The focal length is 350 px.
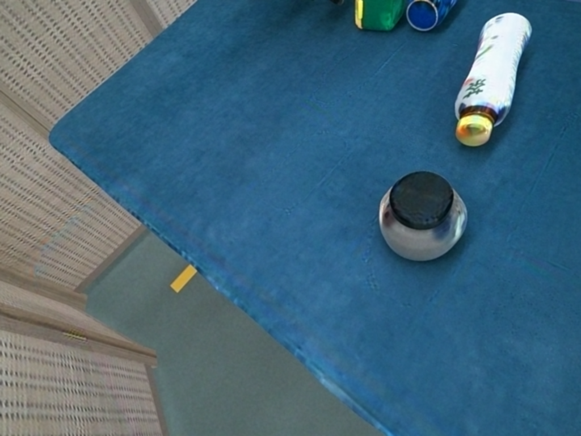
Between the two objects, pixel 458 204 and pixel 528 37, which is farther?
pixel 528 37

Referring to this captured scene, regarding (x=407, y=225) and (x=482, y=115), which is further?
(x=482, y=115)

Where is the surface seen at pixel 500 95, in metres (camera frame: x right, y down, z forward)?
(0.267, -0.155, 0.450)

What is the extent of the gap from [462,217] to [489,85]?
0.193m

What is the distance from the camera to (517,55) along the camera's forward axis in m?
0.490

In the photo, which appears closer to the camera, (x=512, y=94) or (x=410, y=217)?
(x=410, y=217)

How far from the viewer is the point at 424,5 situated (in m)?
0.601

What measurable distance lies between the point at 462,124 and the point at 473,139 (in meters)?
0.026

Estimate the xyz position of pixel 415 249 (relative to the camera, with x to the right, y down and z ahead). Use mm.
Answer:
(139, 35, 394)

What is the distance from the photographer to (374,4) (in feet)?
2.058

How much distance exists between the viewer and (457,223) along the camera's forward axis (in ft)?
1.260

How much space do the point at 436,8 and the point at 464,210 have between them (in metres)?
0.397

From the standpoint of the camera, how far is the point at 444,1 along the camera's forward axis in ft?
1.938

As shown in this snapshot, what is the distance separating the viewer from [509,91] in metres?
0.457

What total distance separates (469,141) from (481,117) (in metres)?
0.034

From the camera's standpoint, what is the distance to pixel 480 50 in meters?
0.512

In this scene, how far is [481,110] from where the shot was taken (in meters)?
0.457
